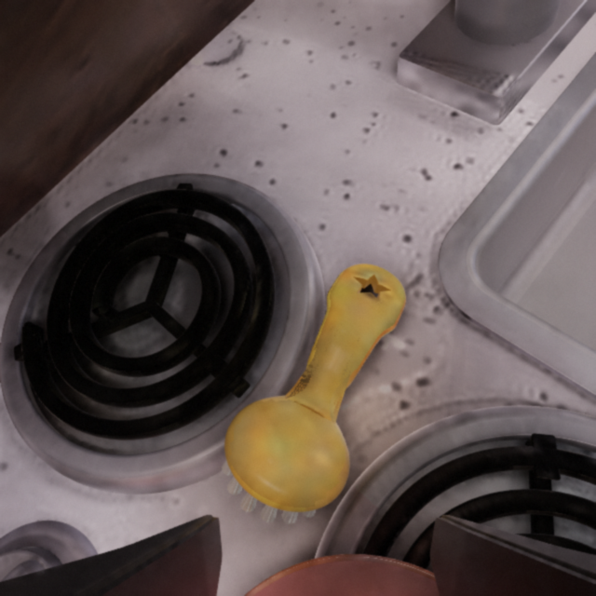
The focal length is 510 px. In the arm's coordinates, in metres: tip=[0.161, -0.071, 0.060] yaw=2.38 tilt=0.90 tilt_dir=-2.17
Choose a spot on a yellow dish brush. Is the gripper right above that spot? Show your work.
Yellow dish brush: pixel (287, 447)
Going straight down, the gripper lands at: (353, 537)
Offset right in the image ≈ -0.016 m
Offset up in the image ≈ 0.023 m
Image right, in the arm's axes = (cos(yaw), sin(yaw)) = (cos(2.38), sin(2.38)) = (-0.724, 0.690)
Image up, in the arm's axes = (-sin(yaw), cos(yaw)) = (-0.690, -0.724)
Move = offset right × image right + offset up × image up = -0.016 × (-0.724, 0.690) + 0.023 × (-0.690, -0.724) = (-0.004, -0.028) m
New position = tip + move = (0.161, -0.071) + (-0.004, -0.028) = (0.157, -0.099) m
Distance to move = √((-0.004)² + (-0.028)²) = 0.028 m
Lined up (within 0.02 m)? 0.028 ≥ 0.02, so no
